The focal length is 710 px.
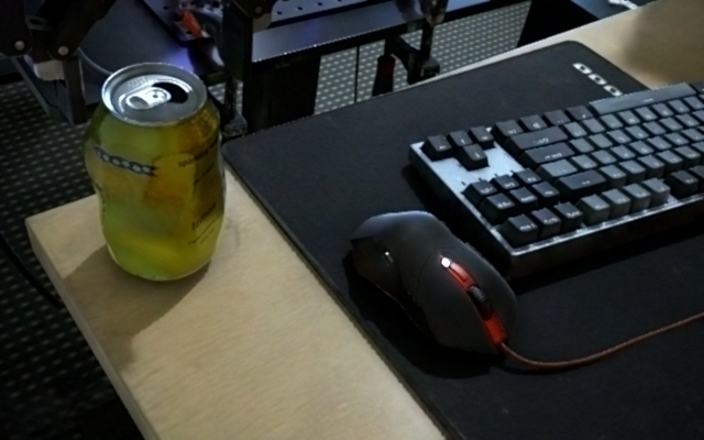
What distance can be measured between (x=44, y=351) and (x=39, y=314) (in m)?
0.09

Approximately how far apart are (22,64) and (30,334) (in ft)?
2.65

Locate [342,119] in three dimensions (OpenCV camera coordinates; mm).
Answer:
(-8, -81, 577)

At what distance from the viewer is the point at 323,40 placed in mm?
725

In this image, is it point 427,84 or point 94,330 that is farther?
point 427,84

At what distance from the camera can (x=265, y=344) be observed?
41.6 cm

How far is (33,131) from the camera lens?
1687 millimetres

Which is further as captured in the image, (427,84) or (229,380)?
(427,84)

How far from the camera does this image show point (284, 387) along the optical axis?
39.7 centimetres

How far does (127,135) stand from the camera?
1.194ft

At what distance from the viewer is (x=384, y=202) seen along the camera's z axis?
1.676 ft

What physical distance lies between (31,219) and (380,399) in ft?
0.83

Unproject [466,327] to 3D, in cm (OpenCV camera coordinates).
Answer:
(6.6, 6.2, 41.1)

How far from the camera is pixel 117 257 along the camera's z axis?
0.43 m

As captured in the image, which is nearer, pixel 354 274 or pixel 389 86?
pixel 354 274

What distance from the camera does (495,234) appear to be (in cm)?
46.4

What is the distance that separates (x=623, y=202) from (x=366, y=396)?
0.22m
